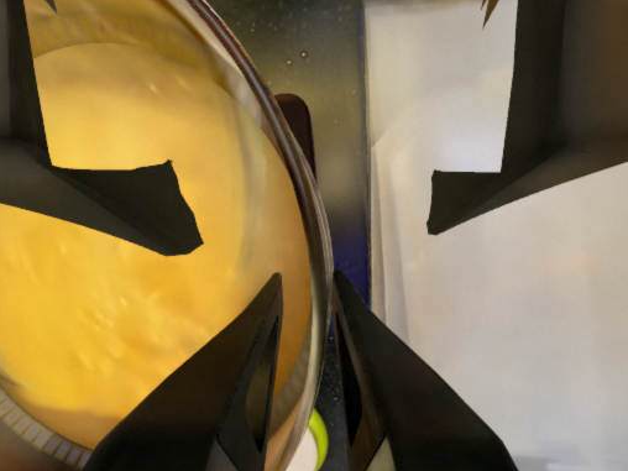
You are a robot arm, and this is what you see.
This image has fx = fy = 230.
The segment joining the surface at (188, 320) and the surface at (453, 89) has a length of 367 mm.
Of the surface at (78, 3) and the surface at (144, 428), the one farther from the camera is the surface at (78, 3).
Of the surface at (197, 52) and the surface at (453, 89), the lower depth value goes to the surface at (197, 52).
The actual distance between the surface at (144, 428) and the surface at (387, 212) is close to 301 mm.
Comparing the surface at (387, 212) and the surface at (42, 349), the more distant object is the surface at (387, 212).
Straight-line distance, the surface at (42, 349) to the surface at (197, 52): 226 mm.
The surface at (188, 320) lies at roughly 144 mm from the camera.
